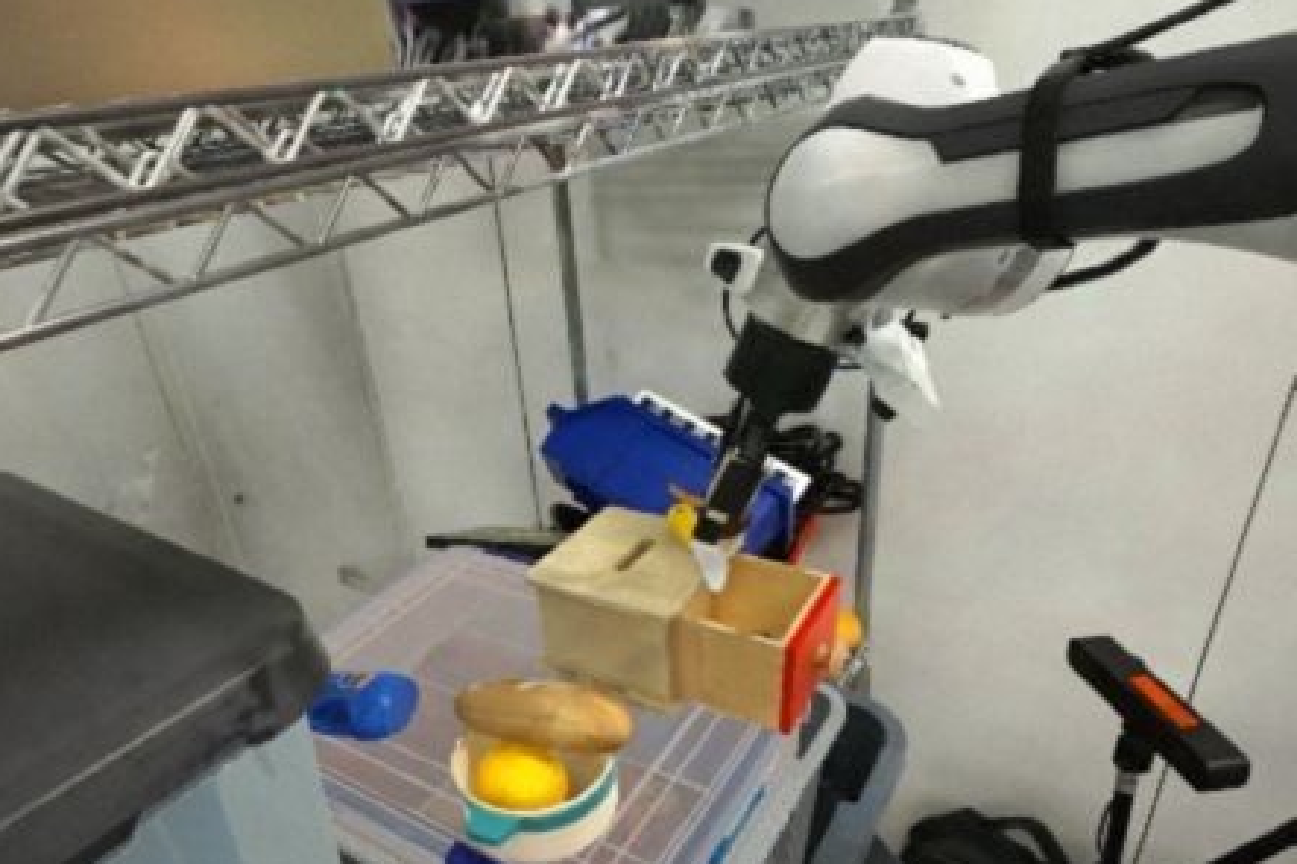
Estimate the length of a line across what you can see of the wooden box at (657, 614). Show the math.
Actual size ≈ 27.6 cm
Opposite edges: (527, 584), (846, 658)
Size in the image = √((846 - 527)² + (658 - 584)²) = 327 px
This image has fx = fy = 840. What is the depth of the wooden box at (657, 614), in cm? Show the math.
Distance from the camera = focal length · actual size / size in the image = 840 · 27.6 / 327 = 70.9 cm
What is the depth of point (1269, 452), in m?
0.999
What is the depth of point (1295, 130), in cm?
28.2
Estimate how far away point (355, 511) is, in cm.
191.2
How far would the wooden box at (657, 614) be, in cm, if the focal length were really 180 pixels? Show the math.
Distance from the camera = focal length · actual size / size in the image = 180 · 27.6 / 327 = 15.2 cm
